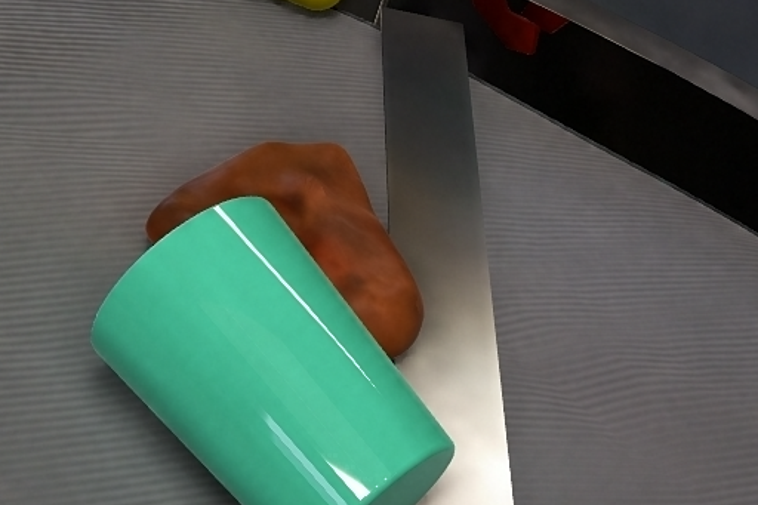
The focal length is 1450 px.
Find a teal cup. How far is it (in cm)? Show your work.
Position in the image: (280, 376)
Edge pixels: (194, 454), (355, 313)
Size in pixels = sqrt((355 - 194)^2 + (454 - 313)^2) = 214 px
True size ≈ 4.2 cm
Depth = focal length * true size / size in pixels = 1450 * 4.2 / 214 = 28.5 cm
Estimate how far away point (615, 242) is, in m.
0.39
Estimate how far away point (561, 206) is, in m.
0.40
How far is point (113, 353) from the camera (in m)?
0.29
